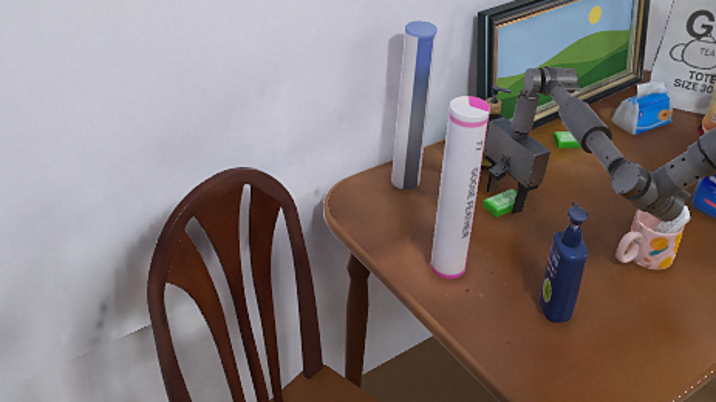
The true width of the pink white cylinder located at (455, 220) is 7 cm.
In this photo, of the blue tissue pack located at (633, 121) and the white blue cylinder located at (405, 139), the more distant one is the blue tissue pack.
